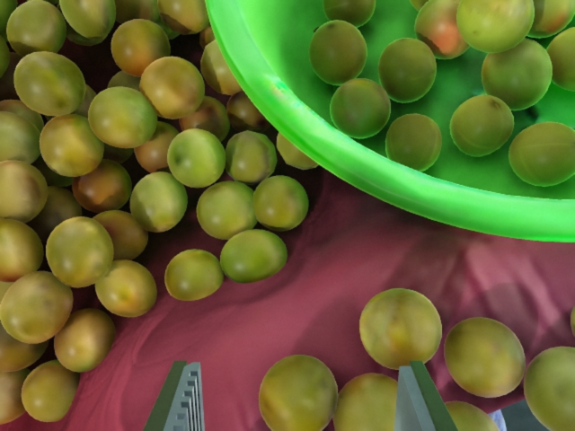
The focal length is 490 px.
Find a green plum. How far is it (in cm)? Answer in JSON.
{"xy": [367, 109], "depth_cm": 25.1}
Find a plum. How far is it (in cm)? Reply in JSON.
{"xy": [407, 57], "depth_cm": 25.2}
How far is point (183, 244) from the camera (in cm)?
29.9
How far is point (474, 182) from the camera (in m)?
0.264
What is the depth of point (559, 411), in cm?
18.7
